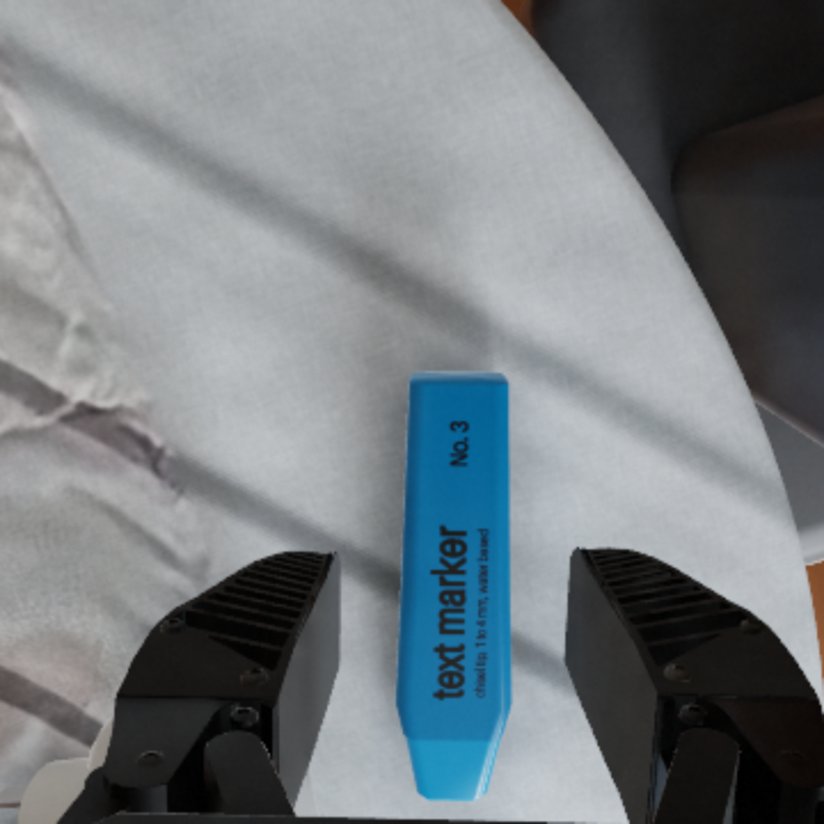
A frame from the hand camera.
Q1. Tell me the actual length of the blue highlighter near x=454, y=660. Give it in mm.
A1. 83 millimeters

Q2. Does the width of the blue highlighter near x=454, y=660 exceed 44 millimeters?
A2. No

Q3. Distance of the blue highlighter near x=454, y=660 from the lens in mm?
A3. 210 millimeters

